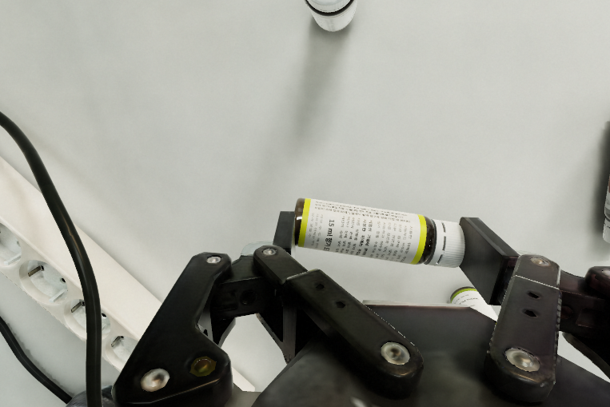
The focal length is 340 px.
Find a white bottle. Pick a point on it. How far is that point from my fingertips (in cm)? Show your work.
Where the fingertips would meet: at (371, 224), depth ≈ 16.9 cm
White bottle: at (315, 222), depth ≈ 15.2 cm
Forward = object depth - fingertip depth = 15.2 - 16.9 = -1.7 cm
Right of the fingertips ≈ -2.9 cm
Down from the fingertips ≈ -0.1 cm
Straight-line distance = sqrt(forward^2 + right^2 + down^2) = sqrt((-1.7)^2 + (-2.9)^2 + (-0.1)^2) = 3.4 cm
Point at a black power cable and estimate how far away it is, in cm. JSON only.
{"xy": [96, 352], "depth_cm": 18.4}
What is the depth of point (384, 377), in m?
0.067
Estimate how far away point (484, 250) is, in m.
0.133
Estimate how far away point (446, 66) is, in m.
0.195
